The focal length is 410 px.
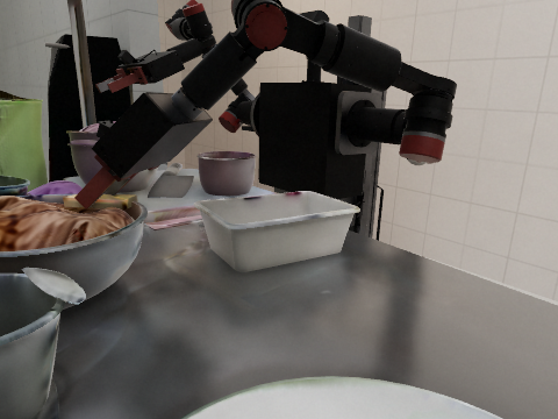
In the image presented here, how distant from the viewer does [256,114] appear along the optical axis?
1.263 meters

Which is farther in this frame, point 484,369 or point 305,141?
point 305,141

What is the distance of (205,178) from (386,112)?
0.443 metres

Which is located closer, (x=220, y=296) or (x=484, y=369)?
(x=484, y=369)

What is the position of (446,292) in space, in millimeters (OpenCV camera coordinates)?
(214, 106, 503)

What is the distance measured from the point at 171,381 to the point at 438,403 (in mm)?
208

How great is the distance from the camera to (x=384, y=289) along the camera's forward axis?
0.509 meters

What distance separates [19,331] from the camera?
0.845 ft

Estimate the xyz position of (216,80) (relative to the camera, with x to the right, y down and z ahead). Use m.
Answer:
(-0.069, -0.144, 0.468)

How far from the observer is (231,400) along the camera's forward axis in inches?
10.14

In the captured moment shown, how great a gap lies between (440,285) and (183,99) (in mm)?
395

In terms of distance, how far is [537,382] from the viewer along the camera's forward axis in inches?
13.19

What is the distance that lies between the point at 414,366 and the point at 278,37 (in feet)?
1.217

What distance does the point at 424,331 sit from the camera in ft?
1.357

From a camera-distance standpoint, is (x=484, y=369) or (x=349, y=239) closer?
(x=484, y=369)

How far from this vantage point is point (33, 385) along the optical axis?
0.283 metres

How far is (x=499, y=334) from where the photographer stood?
0.408 metres
